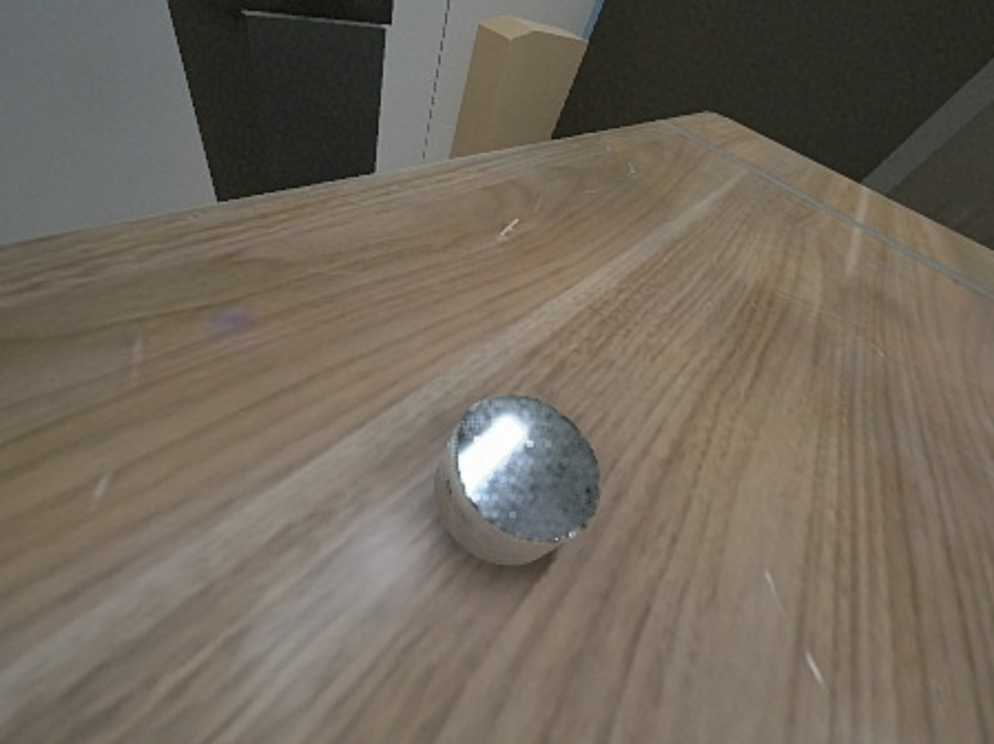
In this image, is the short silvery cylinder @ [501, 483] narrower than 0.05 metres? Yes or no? Yes.
